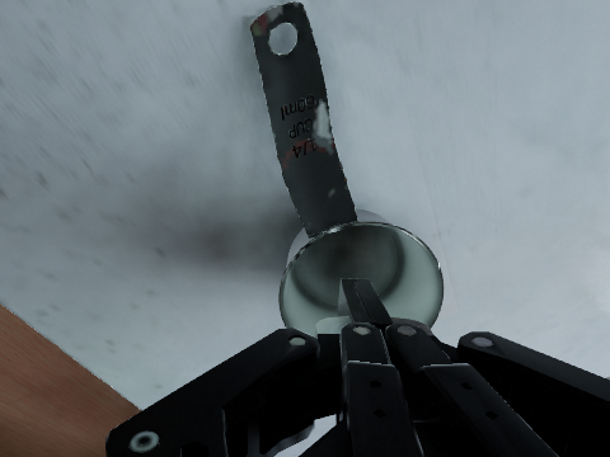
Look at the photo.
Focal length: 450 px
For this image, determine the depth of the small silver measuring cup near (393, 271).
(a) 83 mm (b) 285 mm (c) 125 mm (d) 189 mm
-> d
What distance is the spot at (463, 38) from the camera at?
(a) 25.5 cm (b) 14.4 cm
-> b
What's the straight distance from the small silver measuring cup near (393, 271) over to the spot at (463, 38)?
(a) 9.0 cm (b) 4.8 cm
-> a
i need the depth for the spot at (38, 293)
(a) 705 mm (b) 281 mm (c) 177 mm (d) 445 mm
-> c
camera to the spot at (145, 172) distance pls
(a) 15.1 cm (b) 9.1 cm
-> a
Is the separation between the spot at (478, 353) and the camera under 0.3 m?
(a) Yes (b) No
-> a
